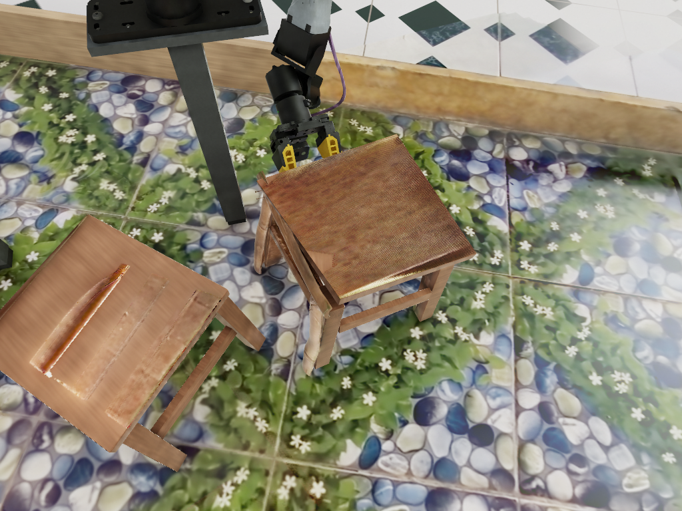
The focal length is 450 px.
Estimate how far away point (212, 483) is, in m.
0.718
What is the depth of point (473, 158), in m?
1.060
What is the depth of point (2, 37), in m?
1.086
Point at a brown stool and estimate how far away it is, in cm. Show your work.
Location: (100, 302)
Opposite edges: (29, 277), (197, 390)
Apparent size = sqrt((197 - 29)^2 + (390 - 277)^2) = 202 px
True size ≈ 27.5 cm
Depth = focal length * true size / apparent size = 450 * 27.5 / 202 = 61.3 cm
